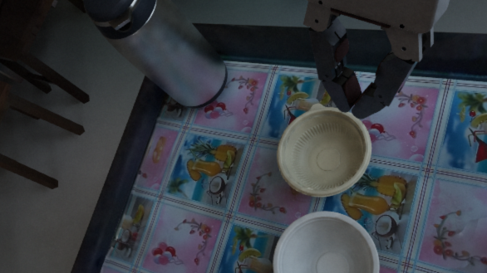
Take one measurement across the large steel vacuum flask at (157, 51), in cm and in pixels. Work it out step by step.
Real span: about 12.0 cm
Opposite edges: (139, 70), (189, 20)
Span in the image = sqrt((189 - 139)^2 + (70 - 20)^2) = 71 px
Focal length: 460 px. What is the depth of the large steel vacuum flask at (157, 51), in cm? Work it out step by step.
Distance = focal length * real span / span in the image = 460 * 12.0 / 71 = 77.7 cm
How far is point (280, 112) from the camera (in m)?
0.83
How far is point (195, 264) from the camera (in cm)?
80.7
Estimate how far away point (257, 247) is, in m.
0.77
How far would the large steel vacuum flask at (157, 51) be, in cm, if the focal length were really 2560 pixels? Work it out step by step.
Distance = focal length * real span / span in the image = 2560 * 12.0 / 71 = 432.7 cm
